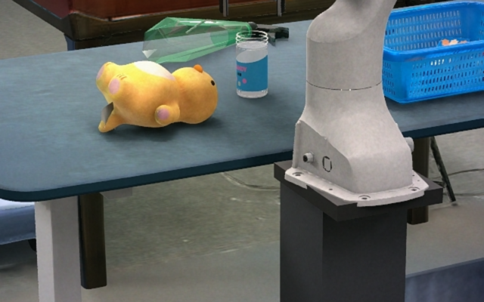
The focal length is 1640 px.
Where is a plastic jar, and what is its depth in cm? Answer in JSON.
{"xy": [249, 50], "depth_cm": 279.7}
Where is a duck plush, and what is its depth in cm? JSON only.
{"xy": [195, 97], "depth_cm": 265.4}
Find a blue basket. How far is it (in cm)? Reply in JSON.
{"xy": [401, 80], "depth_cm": 275.6}
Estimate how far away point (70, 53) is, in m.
3.11
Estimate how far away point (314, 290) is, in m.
2.41
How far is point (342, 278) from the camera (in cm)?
239.5
